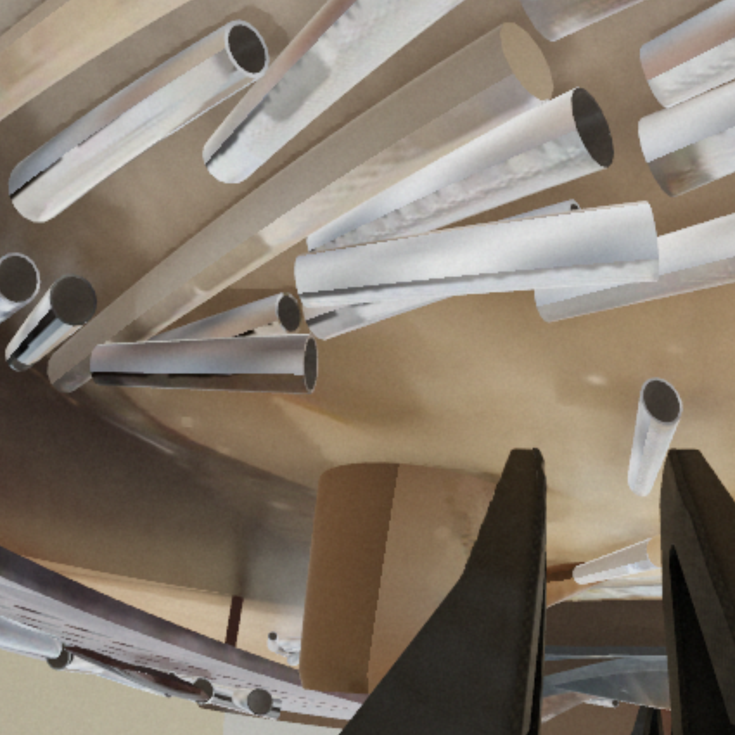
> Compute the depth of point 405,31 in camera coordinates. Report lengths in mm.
62 mm.
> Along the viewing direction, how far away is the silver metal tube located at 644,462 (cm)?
13.4 cm.
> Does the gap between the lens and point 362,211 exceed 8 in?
No.
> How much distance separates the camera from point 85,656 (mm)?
196 mm.
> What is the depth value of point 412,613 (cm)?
15.7 cm.
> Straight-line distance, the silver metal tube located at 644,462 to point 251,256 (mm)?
80 mm.
